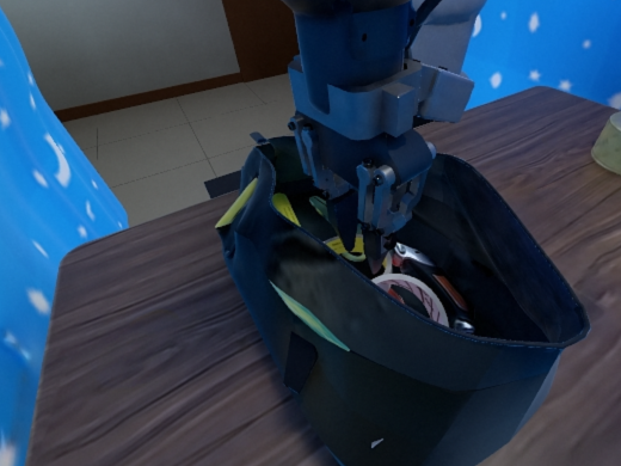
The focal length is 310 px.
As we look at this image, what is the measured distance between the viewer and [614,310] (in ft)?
0.960

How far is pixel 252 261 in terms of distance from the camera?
25.7 cm

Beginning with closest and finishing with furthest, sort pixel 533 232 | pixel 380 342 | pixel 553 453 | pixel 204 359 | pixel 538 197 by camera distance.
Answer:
1. pixel 380 342
2. pixel 553 453
3. pixel 204 359
4. pixel 533 232
5. pixel 538 197

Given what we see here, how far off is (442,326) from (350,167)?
0.317ft

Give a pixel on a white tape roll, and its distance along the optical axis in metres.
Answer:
(441, 317), 0.280 metres

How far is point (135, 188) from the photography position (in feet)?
6.289

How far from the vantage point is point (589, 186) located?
16.69 inches

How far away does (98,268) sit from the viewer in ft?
1.441

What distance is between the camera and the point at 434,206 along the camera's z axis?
1.029 feet

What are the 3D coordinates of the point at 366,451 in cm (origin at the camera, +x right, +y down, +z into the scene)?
(3.5, 12.8, 18.6)

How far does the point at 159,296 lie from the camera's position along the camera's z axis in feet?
1.288

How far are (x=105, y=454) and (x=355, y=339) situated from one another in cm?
25.6

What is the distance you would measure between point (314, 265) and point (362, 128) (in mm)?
83

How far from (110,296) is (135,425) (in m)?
0.161

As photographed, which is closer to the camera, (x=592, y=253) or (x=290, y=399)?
(x=290, y=399)

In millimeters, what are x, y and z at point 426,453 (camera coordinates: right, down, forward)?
(64, 119, 166)

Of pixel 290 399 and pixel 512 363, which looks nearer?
pixel 512 363

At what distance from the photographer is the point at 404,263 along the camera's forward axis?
345 millimetres
